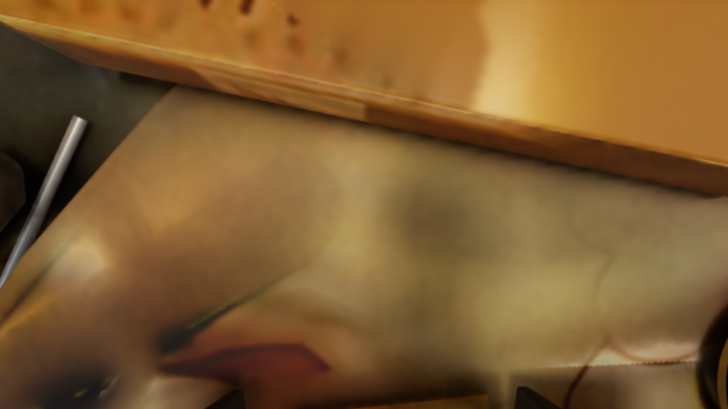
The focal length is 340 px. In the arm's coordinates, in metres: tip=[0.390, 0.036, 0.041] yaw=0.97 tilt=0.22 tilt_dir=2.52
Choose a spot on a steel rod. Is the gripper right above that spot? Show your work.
Steel rod: at (32, 230)
Where the gripper would land: (378, 388)
Offset right in the image: about -0.120 m
Offset up in the image: about 0.055 m
Image right, in the arm's axes = (cos(yaw), sin(yaw)) = (cos(0.97), sin(0.97)) = (0.565, 0.825)
Image up, in the arm's axes = (-sin(yaw), cos(yaw)) = (-0.825, 0.565)
Move = offset right * image right + offset up * image up = -0.120 * (0.565, 0.825) + 0.055 * (-0.825, 0.565) = (-0.113, -0.068) m
Target = tip + move = (0.390, 0.036) + (-0.113, -0.068) = (0.277, -0.032) m
Length of the move = sqrt((-0.113)^2 + (-0.068)^2) = 0.132 m
Lined up (within 0.02 m)? 0.132 >= 0.02, so no
